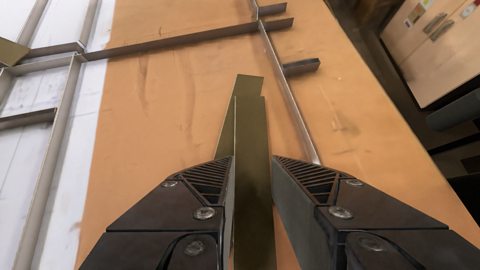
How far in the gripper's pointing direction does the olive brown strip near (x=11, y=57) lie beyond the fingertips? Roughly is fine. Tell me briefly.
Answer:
0.06 m forward.
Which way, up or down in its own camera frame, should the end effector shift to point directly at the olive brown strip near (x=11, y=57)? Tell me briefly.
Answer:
Move up in the image.
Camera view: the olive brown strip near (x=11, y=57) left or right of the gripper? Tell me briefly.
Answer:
Left for the olive brown strip near (x=11, y=57).
